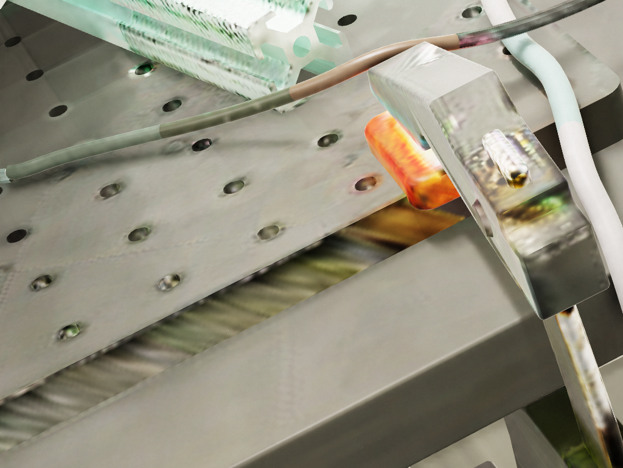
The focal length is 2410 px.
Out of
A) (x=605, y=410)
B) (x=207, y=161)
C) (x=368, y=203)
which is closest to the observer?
(x=605, y=410)

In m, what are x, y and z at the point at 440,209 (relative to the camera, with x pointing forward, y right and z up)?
(0.551, 0.029, 0.005)

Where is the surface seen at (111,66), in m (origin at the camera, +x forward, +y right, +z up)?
(0.645, -0.054, 0.045)

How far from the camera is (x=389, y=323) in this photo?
0.530 metres

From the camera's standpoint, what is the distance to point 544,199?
476 mm

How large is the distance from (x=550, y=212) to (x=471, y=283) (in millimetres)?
59

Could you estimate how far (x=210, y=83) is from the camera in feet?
2.024

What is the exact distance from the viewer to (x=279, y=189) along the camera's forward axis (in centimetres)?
56.6

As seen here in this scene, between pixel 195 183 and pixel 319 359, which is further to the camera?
pixel 195 183

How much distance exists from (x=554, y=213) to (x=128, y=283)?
12.0 centimetres

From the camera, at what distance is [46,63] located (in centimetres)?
65.9

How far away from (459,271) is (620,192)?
0.041 meters

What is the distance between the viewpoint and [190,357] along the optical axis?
545 millimetres

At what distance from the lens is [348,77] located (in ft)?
1.834

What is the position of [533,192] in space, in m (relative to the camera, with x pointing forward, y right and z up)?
(0.476, 0.044, 0.008)

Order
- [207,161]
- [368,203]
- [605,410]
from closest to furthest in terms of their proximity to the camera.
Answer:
[605,410], [368,203], [207,161]

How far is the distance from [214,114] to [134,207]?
1.18 inches

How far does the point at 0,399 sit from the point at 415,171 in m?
0.106

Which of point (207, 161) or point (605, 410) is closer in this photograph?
point (605, 410)

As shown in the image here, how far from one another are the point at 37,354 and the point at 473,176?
11.7cm

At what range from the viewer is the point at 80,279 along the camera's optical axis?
563 mm

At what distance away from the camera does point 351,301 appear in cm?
54.2

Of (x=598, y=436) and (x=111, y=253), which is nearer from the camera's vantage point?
(x=598, y=436)
